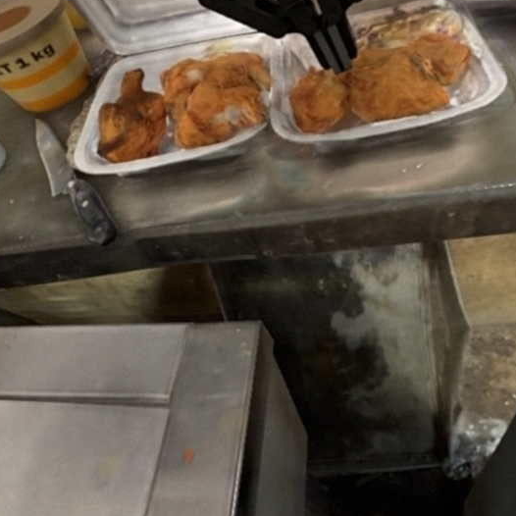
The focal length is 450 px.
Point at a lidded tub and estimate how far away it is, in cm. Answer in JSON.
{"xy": [32, 82], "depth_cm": 53.9}
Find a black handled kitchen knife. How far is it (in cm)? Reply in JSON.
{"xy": [95, 225], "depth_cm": 40.1}
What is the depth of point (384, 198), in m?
0.367
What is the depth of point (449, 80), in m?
0.385
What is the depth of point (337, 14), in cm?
28.0
